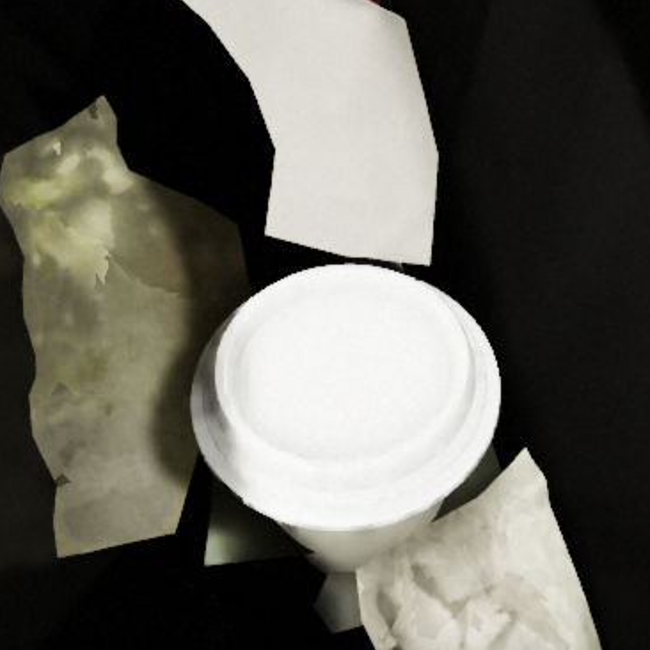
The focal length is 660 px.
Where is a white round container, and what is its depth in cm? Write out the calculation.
Position in the image: (373, 370)
Edges: (252, 507), (441, 291)
Apparent size = sqrt((441 - 252)**2 + (507 - 291)**2) = 287 px
True size ~ 8.7 cm
Depth = focal length * true size / apparent size = 660 * 8.7 / 287 = 20.0 cm
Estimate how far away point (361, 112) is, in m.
0.204
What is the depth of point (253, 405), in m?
0.197
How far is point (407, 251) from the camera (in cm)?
21.9
